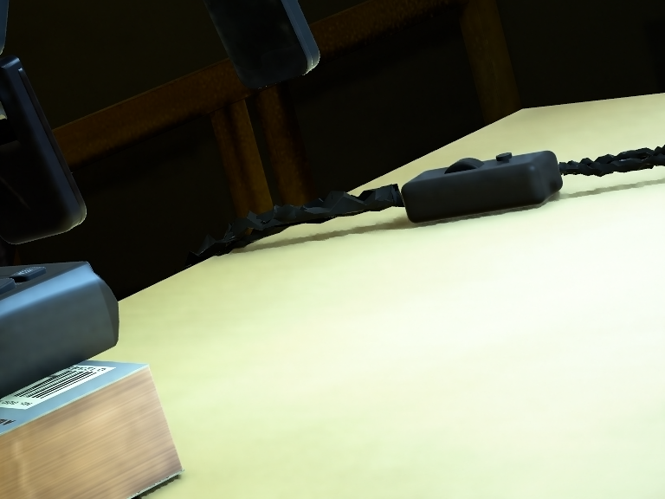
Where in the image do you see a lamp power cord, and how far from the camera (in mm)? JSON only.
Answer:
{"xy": [640, 158], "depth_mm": 848}

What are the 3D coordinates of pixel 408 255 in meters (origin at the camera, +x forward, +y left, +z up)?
(0.845, -0.024, -0.002)

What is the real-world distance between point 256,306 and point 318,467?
19.4 centimetres

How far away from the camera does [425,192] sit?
87.7 centimetres

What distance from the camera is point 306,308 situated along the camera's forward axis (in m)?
0.811

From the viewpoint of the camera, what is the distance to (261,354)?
77.0cm

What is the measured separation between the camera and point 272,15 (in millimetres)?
621

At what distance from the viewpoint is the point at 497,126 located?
1.021 metres

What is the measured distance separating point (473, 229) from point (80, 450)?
0.781 feet

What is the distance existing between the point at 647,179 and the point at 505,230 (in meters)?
0.051

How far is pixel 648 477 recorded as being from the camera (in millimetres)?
568

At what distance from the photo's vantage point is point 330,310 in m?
0.800

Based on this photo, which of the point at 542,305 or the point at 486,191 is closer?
the point at 542,305

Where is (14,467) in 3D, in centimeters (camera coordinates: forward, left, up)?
(63.7, 7.5, -5.1)

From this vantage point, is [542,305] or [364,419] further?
[542,305]

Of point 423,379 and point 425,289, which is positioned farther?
point 425,289

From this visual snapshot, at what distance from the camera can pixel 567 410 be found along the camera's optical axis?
63.2 cm

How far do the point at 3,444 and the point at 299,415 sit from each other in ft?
0.297
